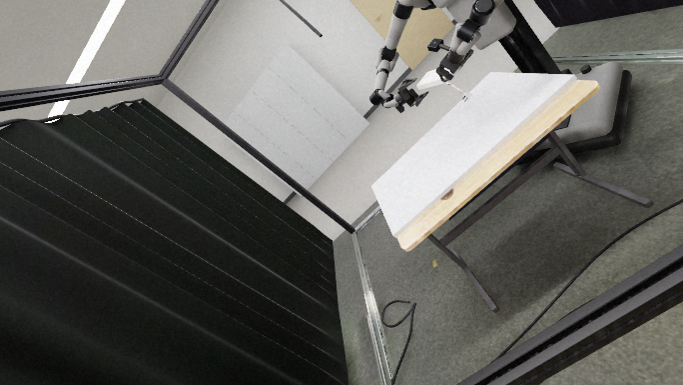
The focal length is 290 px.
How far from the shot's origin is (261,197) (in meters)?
2.504

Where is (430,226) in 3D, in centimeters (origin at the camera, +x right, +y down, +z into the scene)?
(31.7, 12.2, 104.9)

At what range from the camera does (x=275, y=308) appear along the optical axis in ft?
5.295

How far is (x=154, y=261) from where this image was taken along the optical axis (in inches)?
49.74

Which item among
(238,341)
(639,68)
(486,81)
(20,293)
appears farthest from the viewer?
(639,68)

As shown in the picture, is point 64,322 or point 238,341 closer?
point 64,322

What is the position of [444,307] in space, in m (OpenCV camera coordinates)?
(0.524, 0.590, 1.504)

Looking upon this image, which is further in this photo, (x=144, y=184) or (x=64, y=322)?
(x=144, y=184)

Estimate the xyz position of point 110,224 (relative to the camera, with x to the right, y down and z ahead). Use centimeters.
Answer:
(-106.5, 14.7, 126.2)

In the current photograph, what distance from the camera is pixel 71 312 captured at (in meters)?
0.908

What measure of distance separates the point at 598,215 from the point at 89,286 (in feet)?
6.510

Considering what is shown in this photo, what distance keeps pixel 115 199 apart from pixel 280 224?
1.213m

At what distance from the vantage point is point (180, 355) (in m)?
1.056

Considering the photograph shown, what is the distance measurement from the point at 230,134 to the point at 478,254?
1.918m

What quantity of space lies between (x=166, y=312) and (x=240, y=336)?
356mm

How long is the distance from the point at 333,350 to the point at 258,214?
1.146 metres

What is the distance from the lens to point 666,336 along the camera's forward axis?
2.927 ft

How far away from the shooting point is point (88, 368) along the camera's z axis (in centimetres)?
81.6

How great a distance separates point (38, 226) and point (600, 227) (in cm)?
217.1

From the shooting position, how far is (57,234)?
1.029 m

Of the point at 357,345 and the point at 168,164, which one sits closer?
the point at 357,345

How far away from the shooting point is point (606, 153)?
1387 millimetres

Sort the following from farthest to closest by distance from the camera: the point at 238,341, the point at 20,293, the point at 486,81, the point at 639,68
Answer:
the point at 639,68 → the point at 486,81 → the point at 238,341 → the point at 20,293
